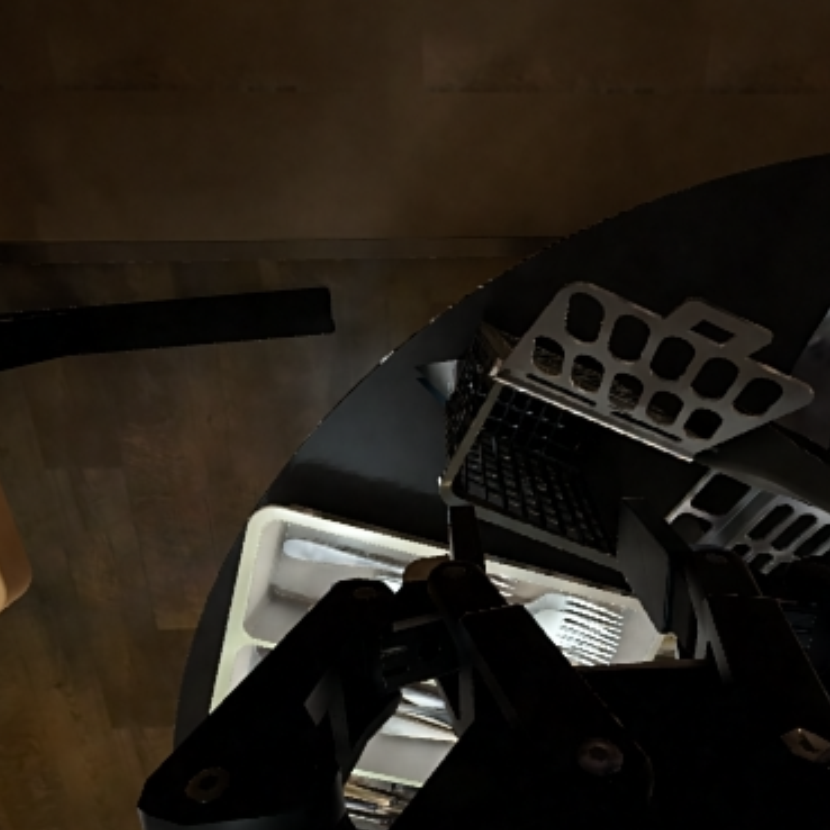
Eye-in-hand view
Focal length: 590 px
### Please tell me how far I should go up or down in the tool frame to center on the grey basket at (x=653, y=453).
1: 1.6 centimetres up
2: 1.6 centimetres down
2

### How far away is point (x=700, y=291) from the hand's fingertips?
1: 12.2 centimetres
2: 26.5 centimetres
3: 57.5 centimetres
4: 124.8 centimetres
2

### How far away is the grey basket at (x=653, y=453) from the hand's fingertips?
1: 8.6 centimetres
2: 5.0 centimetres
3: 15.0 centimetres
3

